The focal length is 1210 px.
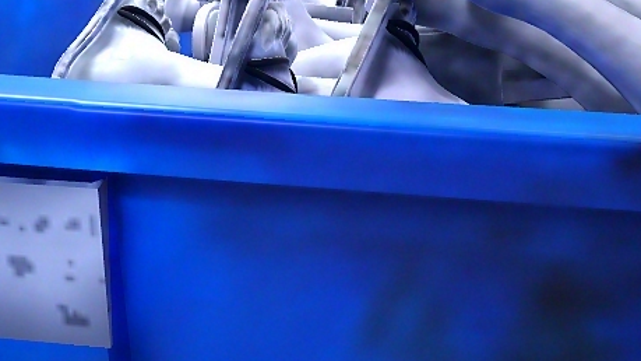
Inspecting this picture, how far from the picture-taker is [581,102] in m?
0.492

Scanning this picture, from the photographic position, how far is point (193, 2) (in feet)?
2.308

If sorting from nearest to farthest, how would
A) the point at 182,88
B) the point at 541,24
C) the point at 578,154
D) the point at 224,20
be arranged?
1. the point at 578,154
2. the point at 182,88
3. the point at 541,24
4. the point at 224,20

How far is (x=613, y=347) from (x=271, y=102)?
0.479 ft

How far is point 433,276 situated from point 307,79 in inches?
4.44

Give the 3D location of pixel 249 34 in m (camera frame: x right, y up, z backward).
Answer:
(-0.026, 0.054, -0.446)

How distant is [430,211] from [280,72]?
0.088m

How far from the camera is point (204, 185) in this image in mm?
419

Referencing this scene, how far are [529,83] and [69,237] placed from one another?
0.208m

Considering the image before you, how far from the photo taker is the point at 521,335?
0.426 metres

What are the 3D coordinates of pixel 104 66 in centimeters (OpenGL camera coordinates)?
(-9.2, 4.9, -51.3)

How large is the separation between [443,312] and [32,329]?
14.9 cm

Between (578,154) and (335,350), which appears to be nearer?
(578,154)

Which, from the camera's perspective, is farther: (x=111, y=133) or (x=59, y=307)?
(x=59, y=307)

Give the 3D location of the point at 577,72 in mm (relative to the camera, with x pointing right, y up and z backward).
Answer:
(102, 43, -486)

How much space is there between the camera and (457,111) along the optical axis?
1.269ft

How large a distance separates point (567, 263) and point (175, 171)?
0.443ft

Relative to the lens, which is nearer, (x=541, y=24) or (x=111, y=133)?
(x=111, y=133)

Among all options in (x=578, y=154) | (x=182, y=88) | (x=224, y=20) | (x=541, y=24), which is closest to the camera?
(x=578, y=154)

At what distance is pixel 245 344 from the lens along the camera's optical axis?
0.445 m

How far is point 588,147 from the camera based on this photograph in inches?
14.53

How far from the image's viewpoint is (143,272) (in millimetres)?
438

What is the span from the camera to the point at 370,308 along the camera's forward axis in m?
0.430
